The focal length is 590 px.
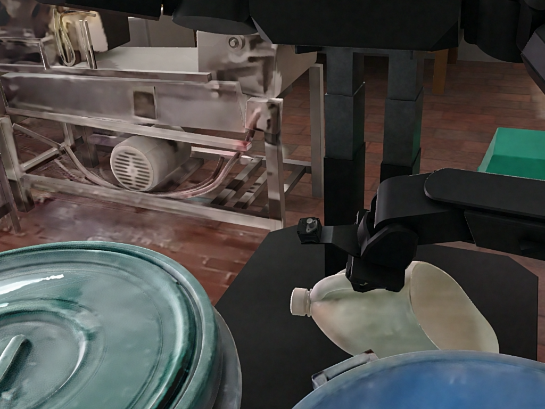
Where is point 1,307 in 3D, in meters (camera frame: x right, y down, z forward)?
(-0.319, 0.121, 0.698)

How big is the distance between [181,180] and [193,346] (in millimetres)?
1499

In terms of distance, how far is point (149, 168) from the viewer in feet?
6.28

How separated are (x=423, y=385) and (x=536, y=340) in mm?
501

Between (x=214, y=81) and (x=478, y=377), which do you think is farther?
(x=214, y=81)

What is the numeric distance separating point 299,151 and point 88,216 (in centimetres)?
88.6

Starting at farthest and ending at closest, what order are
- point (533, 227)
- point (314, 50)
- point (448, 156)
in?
1. point (448, 156)
2. point (314, 50)
3. point (533, 227)

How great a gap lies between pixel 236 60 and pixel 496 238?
1120 millimetres

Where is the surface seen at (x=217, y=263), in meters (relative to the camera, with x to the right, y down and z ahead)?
(-0.163, 0.175, 1.766)

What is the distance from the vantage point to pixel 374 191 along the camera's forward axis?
2.11 metres

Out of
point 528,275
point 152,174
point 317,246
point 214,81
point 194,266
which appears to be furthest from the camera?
point 152,174

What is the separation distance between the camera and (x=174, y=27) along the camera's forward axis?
241.8cm

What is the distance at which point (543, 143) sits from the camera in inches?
75.77

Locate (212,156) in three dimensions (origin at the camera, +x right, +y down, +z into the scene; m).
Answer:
(-0.222, -0.175, 2.180)

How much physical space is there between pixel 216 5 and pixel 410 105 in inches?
12.40

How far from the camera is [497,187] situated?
1.916 ft

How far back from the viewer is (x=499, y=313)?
1137 millimetres

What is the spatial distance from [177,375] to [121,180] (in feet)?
4.92

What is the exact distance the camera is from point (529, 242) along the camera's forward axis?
22.59 inches

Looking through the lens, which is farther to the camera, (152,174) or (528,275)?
(152,174)

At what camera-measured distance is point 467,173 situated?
0.61 m

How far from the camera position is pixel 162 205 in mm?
1868
